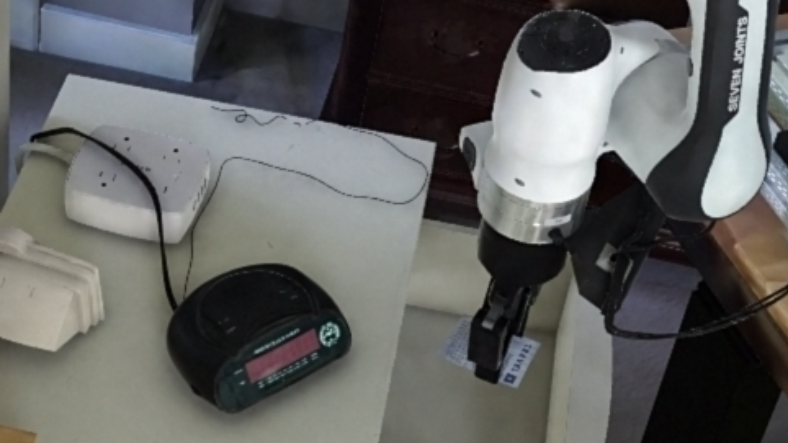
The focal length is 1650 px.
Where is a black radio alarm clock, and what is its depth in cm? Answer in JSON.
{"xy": [288, 314], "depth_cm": 131.8}
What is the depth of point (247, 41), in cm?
274.6
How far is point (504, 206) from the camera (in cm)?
129.0
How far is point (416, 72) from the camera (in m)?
2.265
